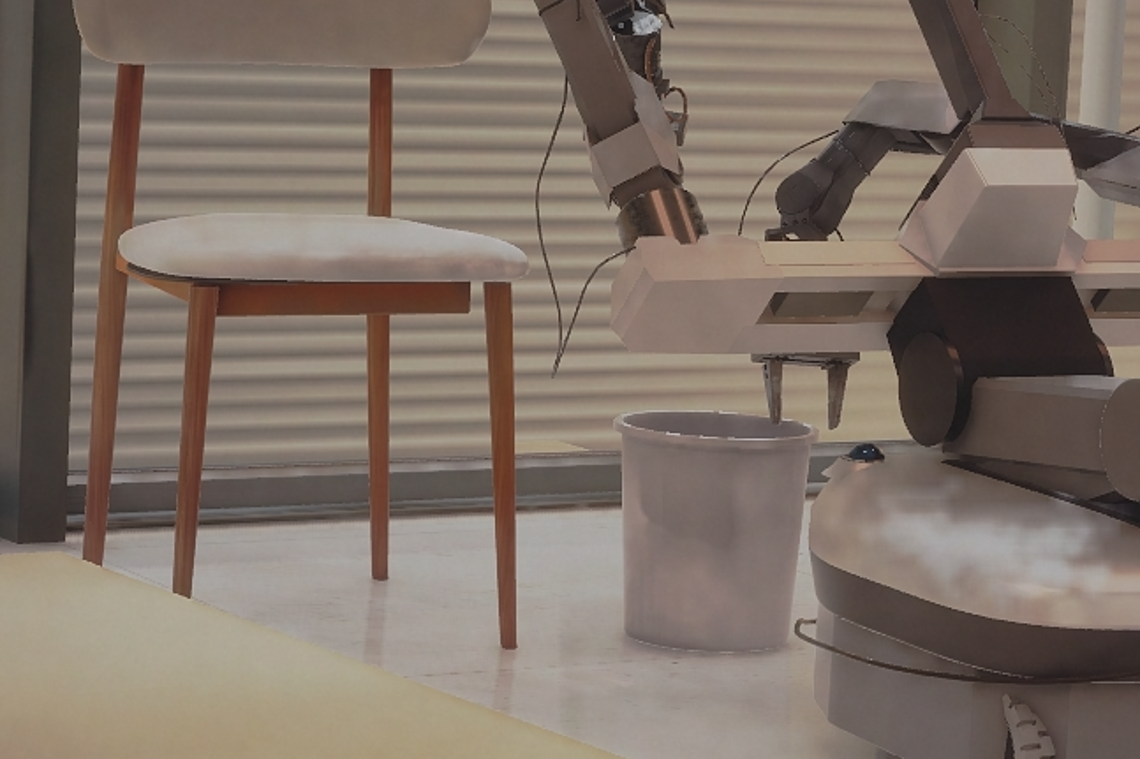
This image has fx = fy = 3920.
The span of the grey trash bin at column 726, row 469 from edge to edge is 0.20 metres.
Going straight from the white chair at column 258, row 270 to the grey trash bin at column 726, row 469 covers 0.56 metres.
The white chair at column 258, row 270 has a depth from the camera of 4.06 metres.
